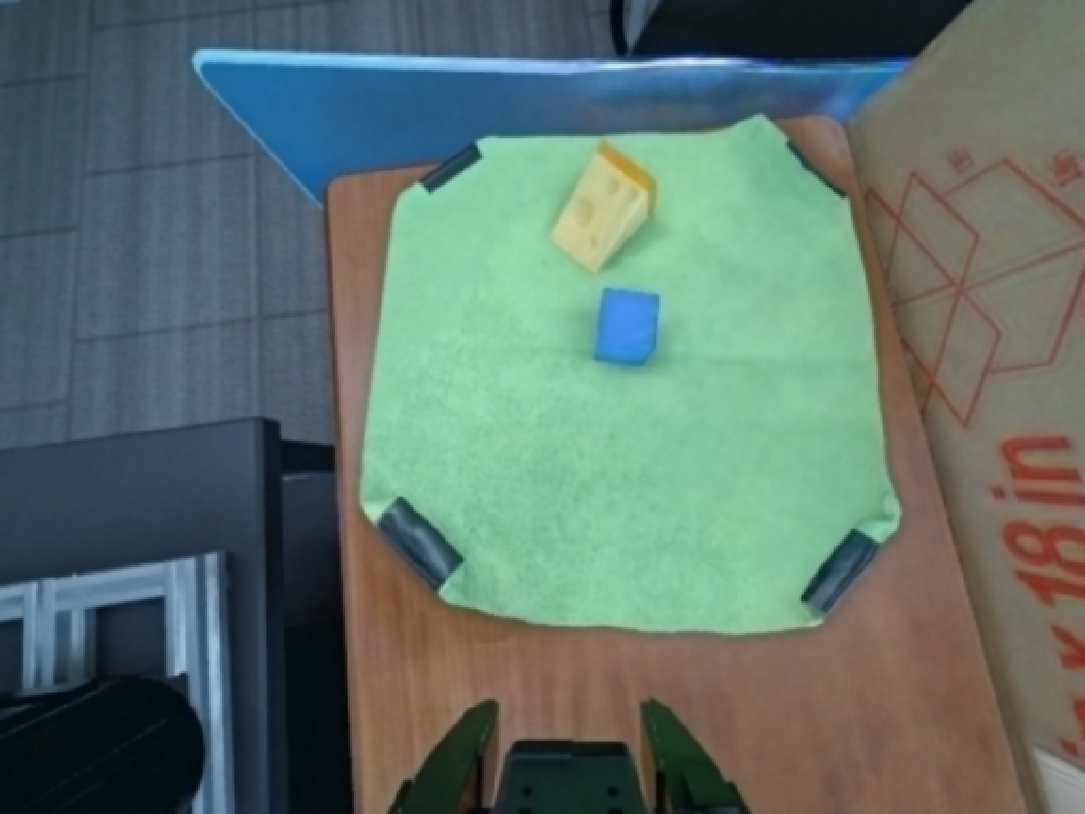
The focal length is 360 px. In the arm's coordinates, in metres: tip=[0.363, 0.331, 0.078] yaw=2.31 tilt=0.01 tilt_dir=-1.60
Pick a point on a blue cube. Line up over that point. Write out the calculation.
Blue cube: at (630, 340)
Going straight down, the gripper lands at: (569, 652)
Offset right in the picture ≈ 0.031 m
Offset up in the picture ≈ 0.159 m
Picture right, in the arm's axes = (cos(yaw), sin(yaw)) = (cos(2.31), sin(2.31)) = (-0.674, 0.739)
Picture up, in the arm's axes = (-sin(yaw), cos(yaw)) = (-0.739, -0.674)
Move = offset right · picture right + offset up · picture up = 0.031 · (-0.674, 0.739) + 0.159 · (-0.739, -0.674) = (-0.138, -0.084) m
New position = tip + move = (0.363, 0.331) + (-0.138, -0.084) = (0.225, 0.247) m
Length of the move = √((-0.138)² + (-0.084)²) = 0.162 m
Already lined up (within 0.02 m)? 0.162 ≥ 0.02, so no
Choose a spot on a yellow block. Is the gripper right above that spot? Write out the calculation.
Yellow block: at (582, 227)
Going straight down, the gripper lands at: (569, 652)
Offset right in the picture ≈ 0.009 m
Offset up in the picture ≈ 0.233 m
Picture right, in the arm's axes = (cos(yaw), sin(yaw)) = (cos(2.31), sin(2.31)) = (-0.674, 0.739)
Picture up, in the arm's axes = (-sin(yaw), cos(yaw)) = (-0.739, -0.674)
Move = offset right · picture right + offset up · picture up = 0.009 · (-0.674, 0.739) + 0.233 · (-0.739, -0.674) = (-0.178, -0.150) m
New position = tip + move = (0.363, 0.331) + (-0.178, -0.150) = (0.185, 0.181) m
Length of the move = √((-0.178)² + (-0.150)²) = 0.233 m
Lined up (within 0.02 m)? 0.233 ≥ 0.02, so no
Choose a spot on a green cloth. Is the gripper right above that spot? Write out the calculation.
Green cloth: at (537, 460)
Going straight down, the gripper lands at: (569, 652)
Offset right in the picture ≈ -0.017 m
Offset up in the picture ≈ 0.100 m
Picture right, in the arm's axes = (cos(yaw), sin(yaw)) = (cos(2.31), sin(2.31)) = (-0.674, 0.739)
Picture up, in the arm's axes = (-sin(yaw), cos(yaw)) = (-0.739, -0.674)
Move = offset right · picture right + offset up · picture up = -0.017 · (-0.674, 0.739) + 0.100 · (-0.739, -0.674) = (-0.062, -0.080) m
New position = tip + move = (0.363, 0.331) + (-0.062, -0.080) = (0.301, 0.251) m
Length of the move = √((-0.062)² + (-0.080)²) = 0.101 m
Lined up (within 0.02 m)? 0.101 ≥ 0.02, so no
